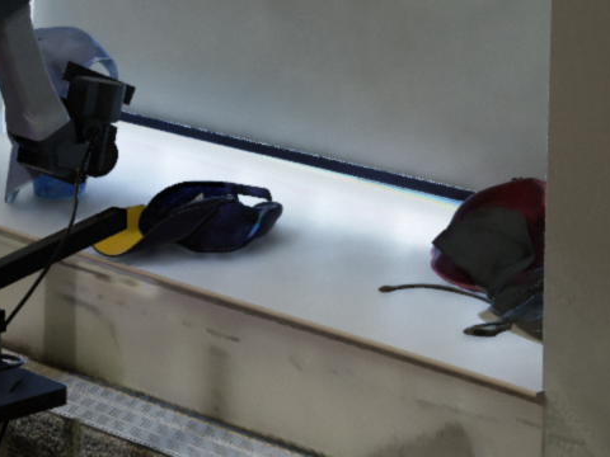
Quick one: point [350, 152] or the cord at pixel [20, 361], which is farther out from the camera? point [350, 152]
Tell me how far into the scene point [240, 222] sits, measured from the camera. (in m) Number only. 3.8
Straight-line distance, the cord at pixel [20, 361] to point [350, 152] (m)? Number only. 0.7
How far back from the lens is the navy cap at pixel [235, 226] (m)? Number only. 3.8
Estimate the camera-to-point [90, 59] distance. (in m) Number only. 3.9
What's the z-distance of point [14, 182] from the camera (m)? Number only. 3.9
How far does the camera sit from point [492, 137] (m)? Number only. 3.9
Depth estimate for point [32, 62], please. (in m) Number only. 3.7
